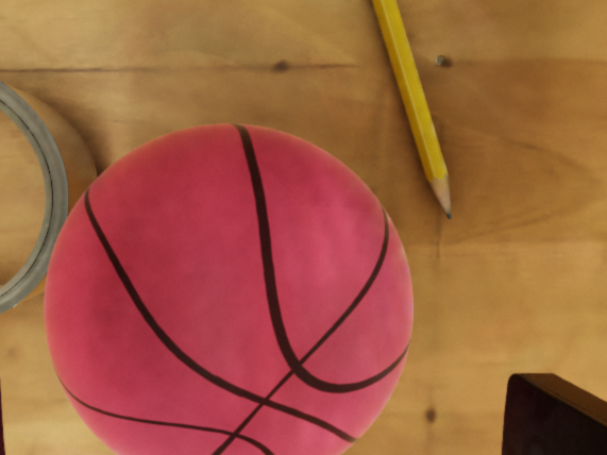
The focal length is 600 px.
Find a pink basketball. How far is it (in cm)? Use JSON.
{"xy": [216, 319], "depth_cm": 14.2}
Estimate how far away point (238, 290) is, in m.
0.143
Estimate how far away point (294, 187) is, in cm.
15.4
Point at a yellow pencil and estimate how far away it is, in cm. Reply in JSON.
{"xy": [412, 86], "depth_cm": 24.1}
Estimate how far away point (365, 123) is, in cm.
25.0
